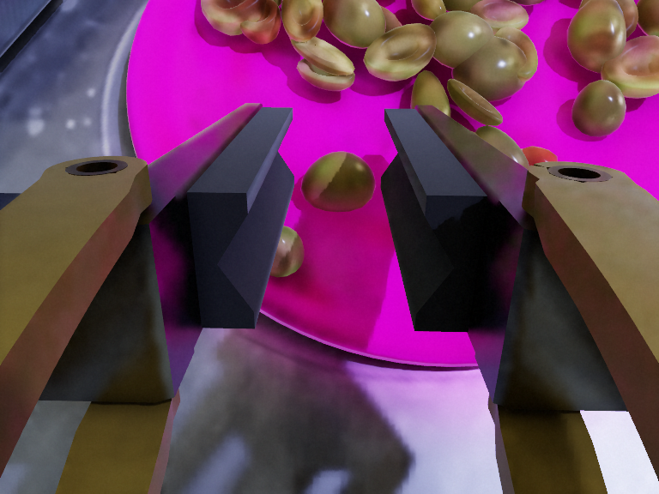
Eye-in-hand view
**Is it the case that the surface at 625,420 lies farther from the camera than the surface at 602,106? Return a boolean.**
False

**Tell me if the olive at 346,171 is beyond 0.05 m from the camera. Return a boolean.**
True

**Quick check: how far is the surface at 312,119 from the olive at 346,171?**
Somewhere around 0.028 m.

